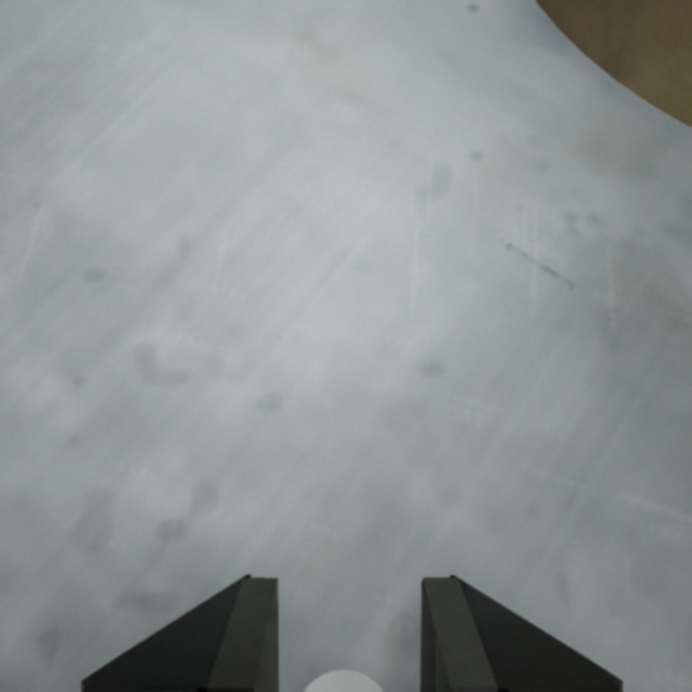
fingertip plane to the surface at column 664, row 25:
6.7 centimetres
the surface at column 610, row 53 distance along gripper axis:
8.6 centimetres
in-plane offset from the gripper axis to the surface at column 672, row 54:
7.9 centimetres to the right / 11.8 centimetres up
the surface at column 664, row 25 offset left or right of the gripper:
7.6 centimetres to the right
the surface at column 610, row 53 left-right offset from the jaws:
6.9 centimetres to the right
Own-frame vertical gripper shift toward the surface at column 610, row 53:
up
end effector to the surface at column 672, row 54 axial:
7.1 centimetres
